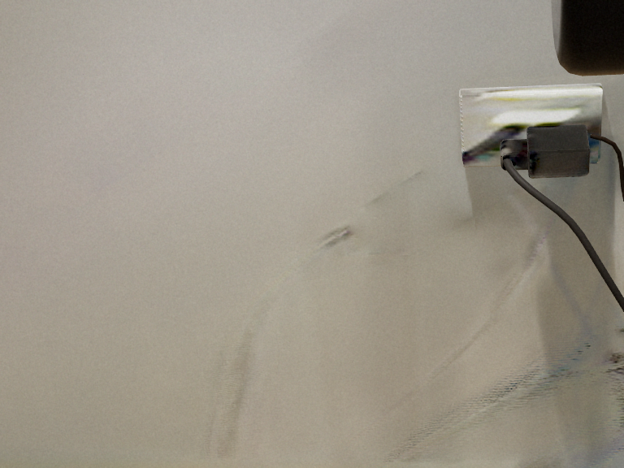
the point at column 356, row 8-the point at column 513, row 301 closer to camera = point at column 356, row 8
the point at column 431, row 431 → the point at column 356, row 8 length (m) = 0.55
estimated depth of the point at column 327, row 317 (m) = 1.31
measured depth of the point at column 431, row 431 (m) = 1.40
distance camera to the point at column 606, row 327 (m) = 1.27
range the point at column 455, row 331 to the point at column 61, row 196 (m) = 0.44
the point at column 61, row 196 depth estimate (m) = 1.25
estimated depth of the point at column 455, row 331 (m) = 1.30
